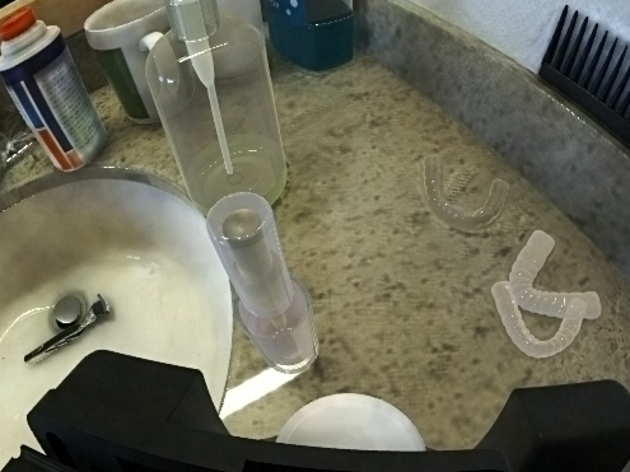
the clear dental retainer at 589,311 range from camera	19.9 cm.
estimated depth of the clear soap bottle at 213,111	19.3 cm.
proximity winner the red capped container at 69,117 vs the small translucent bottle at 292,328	The small translucent bottle.
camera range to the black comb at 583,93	20.5 cm.
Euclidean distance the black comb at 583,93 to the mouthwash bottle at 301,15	25.4 cm.
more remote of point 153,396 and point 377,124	Point 377,124.
